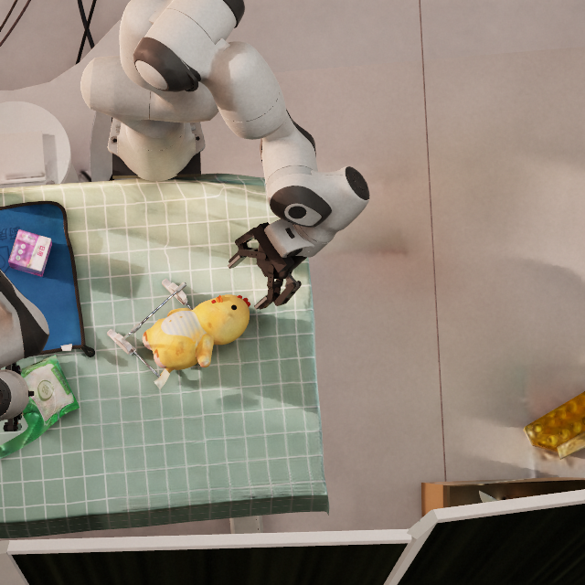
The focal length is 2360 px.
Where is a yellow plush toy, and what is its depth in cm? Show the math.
Pixel: (174, 338)
Opposite edges: (153, 355), (249, 310)
Size in the image = sqrt((249 - 153)^2 + (355 - 310)^2) = 106 px
Real size ≈ 20.1 cm
Distance = focal length * real size / size in the image = 2360 * 20.1 / 106 = 447.5 cm
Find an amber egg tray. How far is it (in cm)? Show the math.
Pixel: (562, 429)
Opposite edges: (553, 409), (577, 451)
Size in the image = sqrt((577 - 553)^2 + (451 - 409)^2) = 48 px
Real size ≈ 11.1 cm
Distance = focal length * real size / size in the image = 2360 * 11.1 / 48 = 545.8 cm
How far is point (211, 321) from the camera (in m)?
4.392
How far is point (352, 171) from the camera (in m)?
4.175
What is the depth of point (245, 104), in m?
3.911
